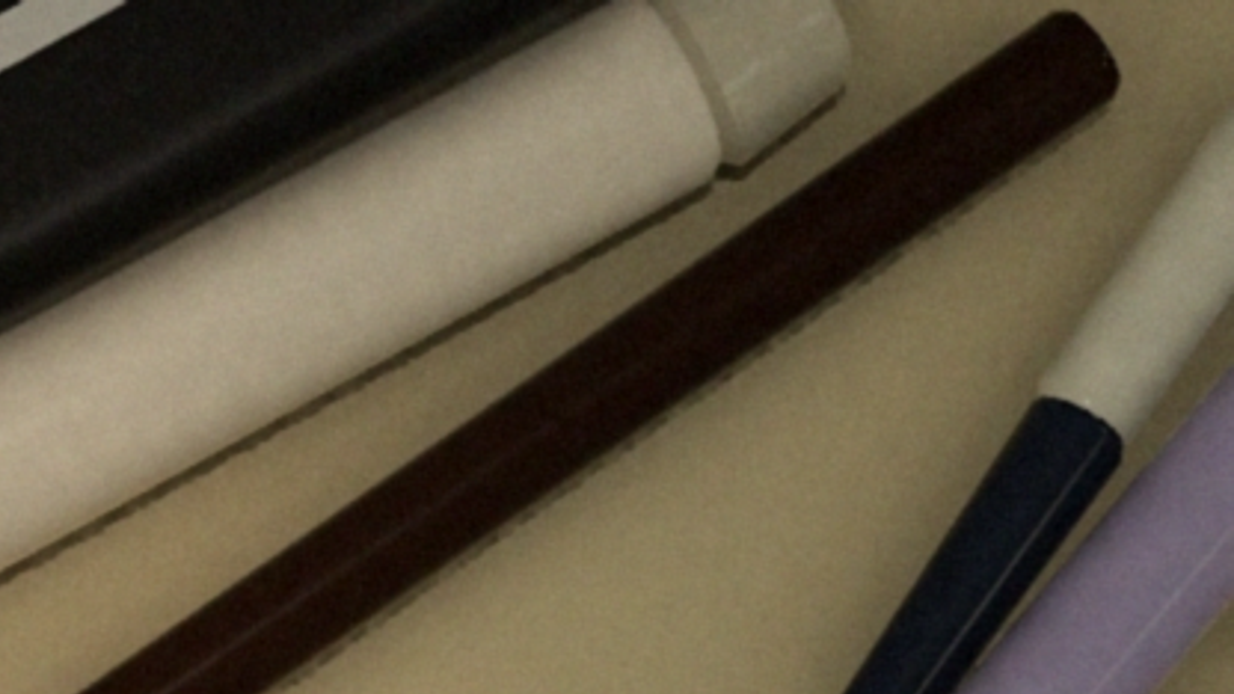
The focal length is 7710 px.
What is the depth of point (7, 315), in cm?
55.0
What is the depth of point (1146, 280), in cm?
55.5
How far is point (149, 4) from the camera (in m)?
0.550
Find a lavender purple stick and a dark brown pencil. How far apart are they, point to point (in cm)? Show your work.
Lavender purple stick: pixel (1140, 621), depth ≈ 54.7 cm
Dark brown pencil: pixel (953, 161), depth ≈ 55.8 cm
Gap across the image ≈ 3.5 cm
Depth gap = 55.8 - 54.7 = 1.1 cm
Total distance = sqrt(gap across the image^2 + depth gap^2) = sqrt(3.5^2 + 1.1^2) = 3.7 cm
